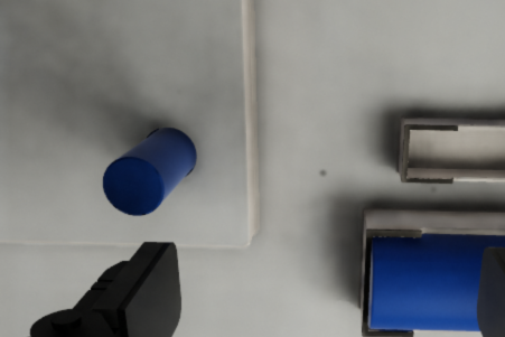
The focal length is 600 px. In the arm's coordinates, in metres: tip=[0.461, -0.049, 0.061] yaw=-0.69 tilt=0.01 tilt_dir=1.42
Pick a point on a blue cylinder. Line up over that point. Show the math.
Blue cylinder: pixel (138, 170)
Going straight down, the gripper lands at: (332, 203)
Offset right in the image ≈ -0.050 m
Offset up in the image ≈ 0.025 m
Image right, in the arm's axes = (cos(yaw), sin(yaw)) = (cos(-0.69), sin(-0.69)) = (0.771, -0.637)
Image up, in the arm's axes = (-sin(yaw), cos(yaw)) = (0.637, 0.771)
Move = offset right * image right + offset up * image up = -0.050 * (0.771, -0.637) + 0.025 * (0.637, 0.771) = (-0.023, 0.051) m
New position = tip + move = (0.461, -0.049) + (-0.023, 0.051) = (0.438, 0.002) m
Length of the move = sqrt((-0.023)^2 + 0.051^2) = 0.056 m
Already lined up (within 0.02 m)? 0.056 >= 0.02, so no
